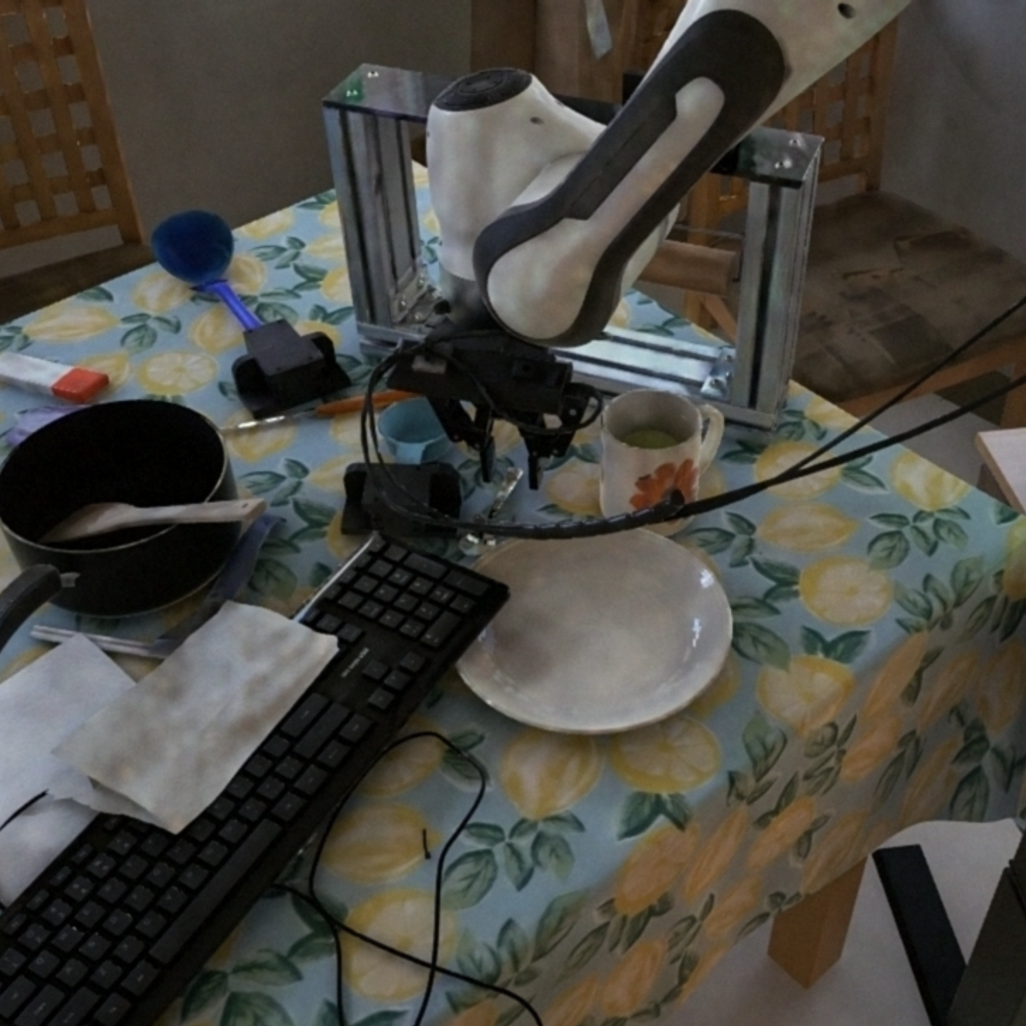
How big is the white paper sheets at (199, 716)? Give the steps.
Real size ~ 19.3 cm
Endpoints: (94, 809), (304, 625)
Size in the image = sqrt((304 - 94)**2 + (809 - 625)**2) = 279 px
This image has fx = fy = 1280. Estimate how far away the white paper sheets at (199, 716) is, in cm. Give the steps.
Depth = focal length * real size / size in the image = 1280 * 19.3 / 279 = 88.5 cm
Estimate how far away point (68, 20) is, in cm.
182.3
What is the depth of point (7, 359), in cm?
126.6
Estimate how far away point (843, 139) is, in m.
2.068
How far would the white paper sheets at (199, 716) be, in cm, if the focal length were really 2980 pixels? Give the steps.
Depth = focal length * real size / size in the image = 2980 * 19.3 / 279 = 206.1 cm
